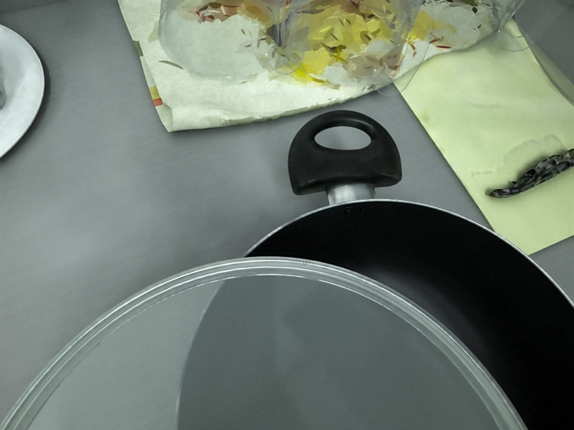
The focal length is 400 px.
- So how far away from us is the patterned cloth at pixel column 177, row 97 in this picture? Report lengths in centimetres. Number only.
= 39.8
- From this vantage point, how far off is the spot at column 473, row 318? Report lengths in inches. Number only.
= 12.6
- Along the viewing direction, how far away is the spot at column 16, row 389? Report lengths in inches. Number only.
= 11.3
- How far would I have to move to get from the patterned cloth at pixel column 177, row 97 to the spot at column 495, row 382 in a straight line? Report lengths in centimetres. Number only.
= 35.6
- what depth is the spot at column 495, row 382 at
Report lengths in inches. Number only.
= 7.4
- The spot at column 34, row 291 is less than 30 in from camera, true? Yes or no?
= yes
